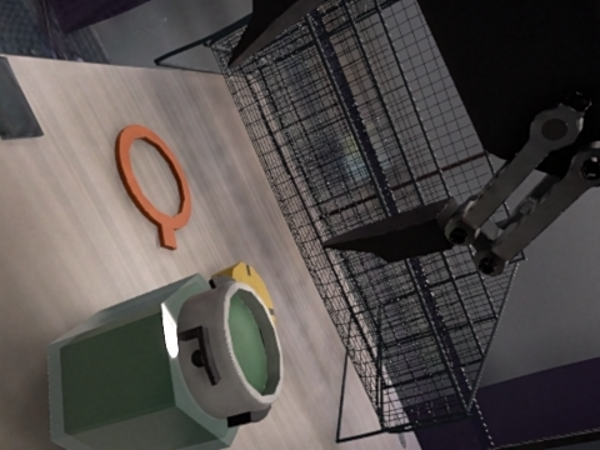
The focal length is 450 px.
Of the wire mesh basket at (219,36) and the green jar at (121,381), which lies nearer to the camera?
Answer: green jar
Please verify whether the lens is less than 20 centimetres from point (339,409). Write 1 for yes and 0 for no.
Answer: 0
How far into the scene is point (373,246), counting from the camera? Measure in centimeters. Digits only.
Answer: 17.9
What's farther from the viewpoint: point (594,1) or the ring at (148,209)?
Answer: ring at (148,209)
